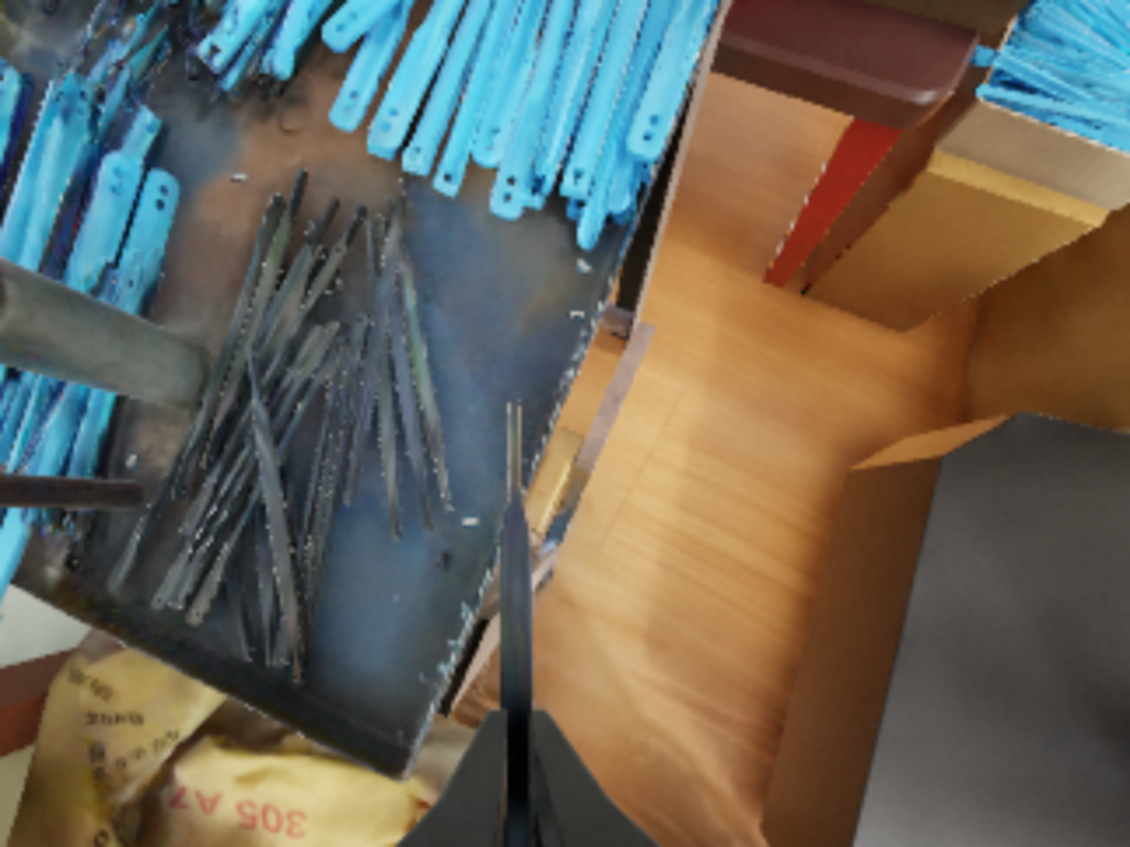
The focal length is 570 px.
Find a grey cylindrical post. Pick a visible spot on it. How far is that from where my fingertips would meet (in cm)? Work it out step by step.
Where the fingertips would meet: pixel (517, 740), depth ≈ 10.2 cm
Grey cylindrical post: pixel (36, 320), depth ≈ 14.7 cm
Forward = object depth - fingertip depth = 14.7 - 10.2 = 4.5 cm
Right of the fingertips ≈ -12.3 cm
Down from the fingertips ≈ -8.6 cm
Distance = sqrt(forward^2 + right^2 + down^2) = sqrt(4.5^2 + (-12.3)^2 + (-8.6)^2) = 15.7 cm
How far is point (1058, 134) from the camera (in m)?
0.46
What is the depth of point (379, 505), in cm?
20.5
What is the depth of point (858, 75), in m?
0.47
